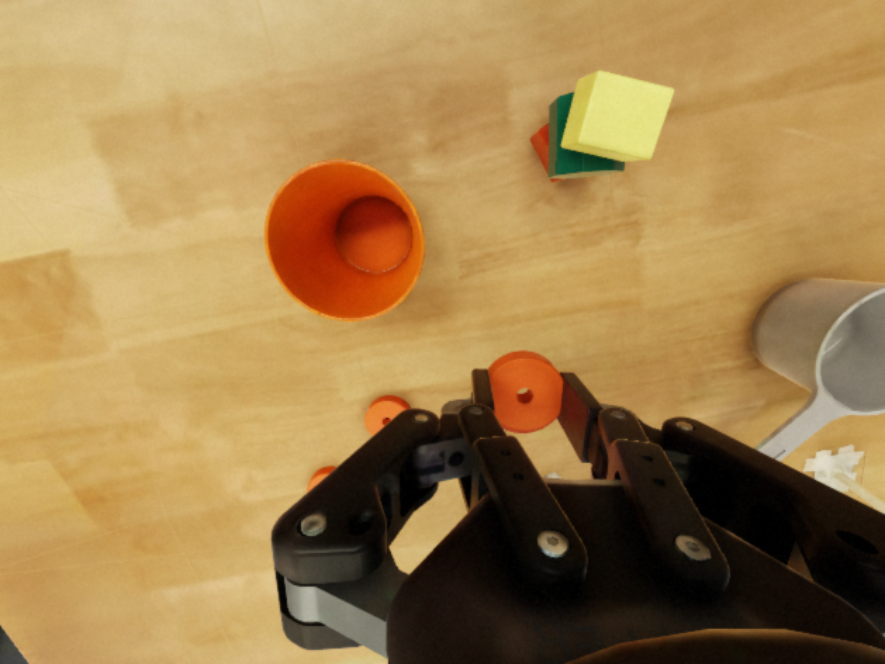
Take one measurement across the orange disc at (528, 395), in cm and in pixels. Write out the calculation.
Actual span ≈ 3.8 cm
Opposite edges: (521, 350), (534, 431)
Apparent span = √((534 − 521)² + (431 − 350)²) = 82 px
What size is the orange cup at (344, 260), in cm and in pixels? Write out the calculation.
Actual span ≈ 7.7 cm
Opposite edges: (344, 160), (344, 322)
Apparent span = 322 − 160 = 162 px
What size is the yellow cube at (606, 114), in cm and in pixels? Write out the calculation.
Actual span ≈ 4.1 cm
Opposite edges: (571, 106), (660, 128)
Apparent span = √((660 − 571)² + (128 − 106)²) = 92 px
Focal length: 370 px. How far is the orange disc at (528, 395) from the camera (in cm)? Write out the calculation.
Distance from the camera = focal length × actual span ÷ apparent span = 370 × 3.8 ÷ 82 = 17.1 cm
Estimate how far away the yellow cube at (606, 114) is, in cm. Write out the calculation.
Distance from the camera = focal length × actual span ÷ apparent span = 370 × 4.1 ÷ 92 = 16.5 cm
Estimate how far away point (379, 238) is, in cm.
25.4
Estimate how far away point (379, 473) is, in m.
0.09
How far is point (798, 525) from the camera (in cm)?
8.4
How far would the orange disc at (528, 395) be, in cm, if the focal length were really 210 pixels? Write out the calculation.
Distance from the camera = focal length × actual span ÷ apparent span = 210 × 3.8 ÷ 82 = 9.7 cm
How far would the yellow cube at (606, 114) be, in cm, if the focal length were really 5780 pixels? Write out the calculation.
Distance from the camera = focal length × actual span ÷ apparent span = 5780 × 4.1 ÷ 92 = 257.6 cm
